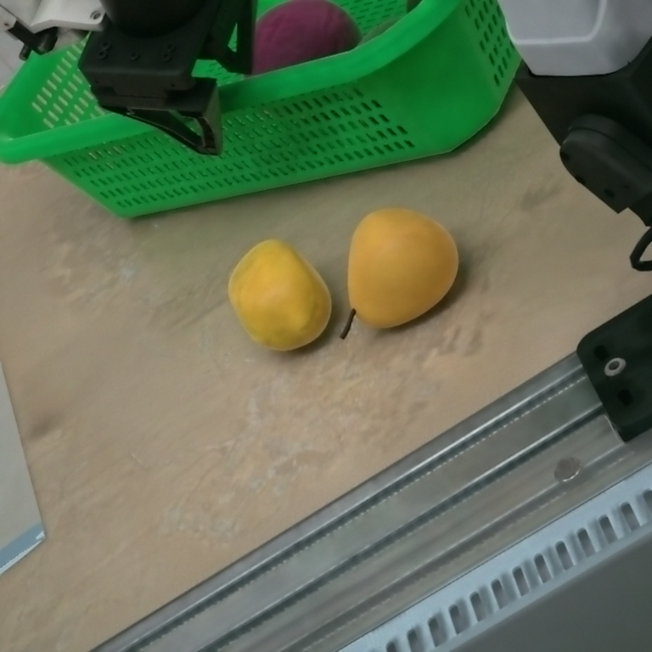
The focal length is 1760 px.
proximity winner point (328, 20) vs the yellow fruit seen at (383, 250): The yellow fruit seen at (383, 250).
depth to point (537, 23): 66.9cm.
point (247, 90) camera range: 94.7cm.
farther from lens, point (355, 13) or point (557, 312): Point (355, 13).
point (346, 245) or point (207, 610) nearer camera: Point (207, 610).
